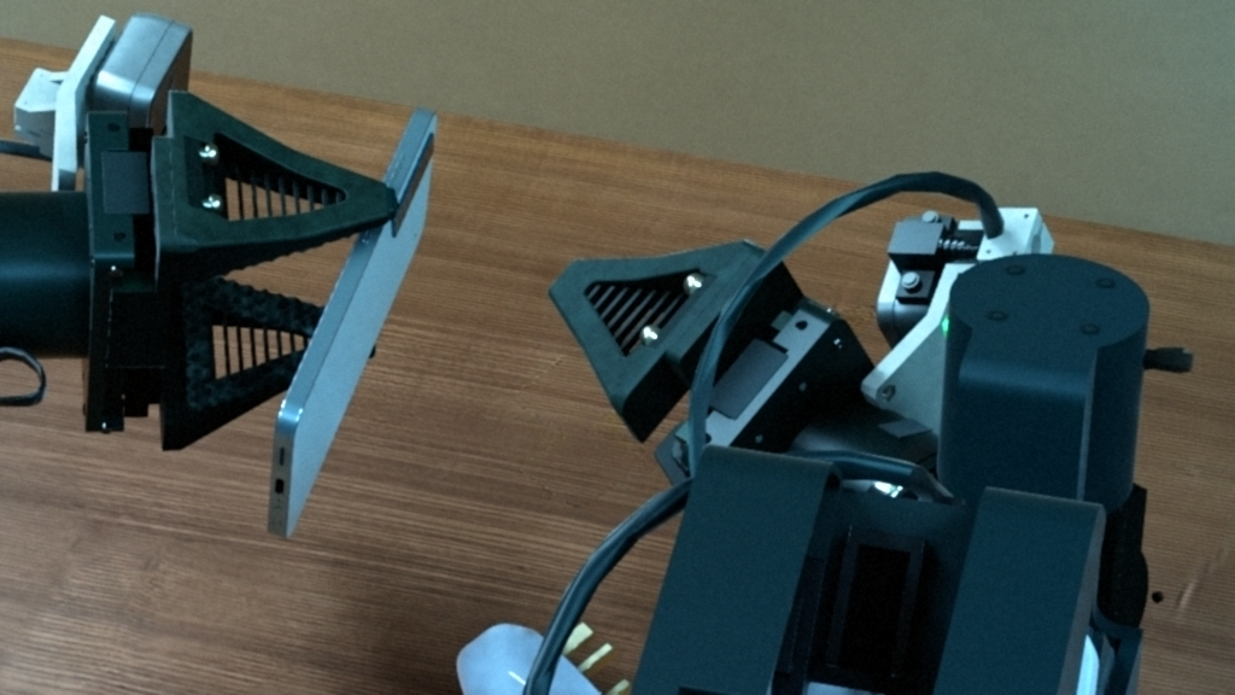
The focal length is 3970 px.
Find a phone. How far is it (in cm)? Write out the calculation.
Pixel: (312, 409)
Endpoints: (267, 512), (436, 125)
Size in the image = √((436 - 267)² + (512 - 125)²) = 422 px
True size ≈ 15.0 cm
Distance from the camera = focal length · true size / size in the image = 3970 · 15.0 / 422 = 141.1 cm
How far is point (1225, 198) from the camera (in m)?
1.644
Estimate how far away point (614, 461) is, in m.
1.551
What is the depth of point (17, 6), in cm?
177.9
